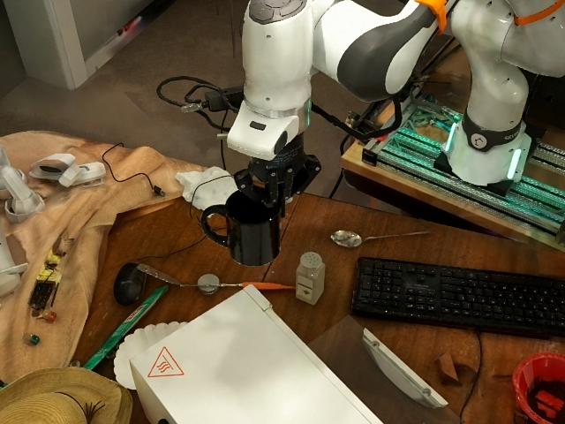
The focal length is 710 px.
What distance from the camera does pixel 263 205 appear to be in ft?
3.60

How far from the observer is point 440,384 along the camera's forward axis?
122.7 cm

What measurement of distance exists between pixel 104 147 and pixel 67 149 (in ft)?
0.28

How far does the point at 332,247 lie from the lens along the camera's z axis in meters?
1.45

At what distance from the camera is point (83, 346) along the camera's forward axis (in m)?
1.28

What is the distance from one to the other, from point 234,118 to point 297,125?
6.861 ft

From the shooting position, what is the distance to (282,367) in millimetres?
1018

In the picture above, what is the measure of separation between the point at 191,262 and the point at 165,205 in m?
0.18

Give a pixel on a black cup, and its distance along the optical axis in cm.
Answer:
(263, 246), 105.9 cm

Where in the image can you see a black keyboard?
(438,289)

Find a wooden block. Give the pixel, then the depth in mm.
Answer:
[441, 364], 1229 mm

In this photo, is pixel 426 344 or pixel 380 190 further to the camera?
pixel 380 190

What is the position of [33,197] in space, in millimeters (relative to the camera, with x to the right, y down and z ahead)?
(-522, -30, 1482)

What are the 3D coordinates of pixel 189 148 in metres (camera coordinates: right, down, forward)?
(-0.373, -0.253, 2.840)

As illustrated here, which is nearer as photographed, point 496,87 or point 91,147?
point 496,87

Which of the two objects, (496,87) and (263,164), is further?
(496,87)

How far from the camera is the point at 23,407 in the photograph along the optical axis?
104.3 cm

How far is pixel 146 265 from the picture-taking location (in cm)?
139.4

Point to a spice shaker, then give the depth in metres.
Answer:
[308,279], 1.295 metres

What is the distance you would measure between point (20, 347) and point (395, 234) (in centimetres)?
75.6

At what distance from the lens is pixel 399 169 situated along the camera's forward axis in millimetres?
1625
